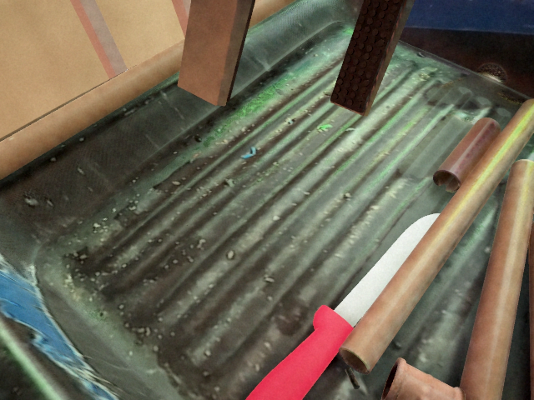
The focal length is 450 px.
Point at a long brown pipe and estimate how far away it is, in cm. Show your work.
Pixel: (26, 142)
Endpoints: (84, 95), (99, 119)
Span in pixels = √((99 − 84)² + (119 − 95)²) = 28 px
True span ≈ 1.9 cm
Depth = focal length × true span / span in pixels = 450 × 1.9 / 28 = 30.5 cm
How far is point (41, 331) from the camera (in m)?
0.212
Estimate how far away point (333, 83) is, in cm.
41.0
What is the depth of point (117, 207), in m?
0.322
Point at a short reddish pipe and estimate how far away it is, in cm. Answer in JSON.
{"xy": [486, 132], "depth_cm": 34.1}
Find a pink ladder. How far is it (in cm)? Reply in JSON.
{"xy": [88, 20], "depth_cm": 86.7}
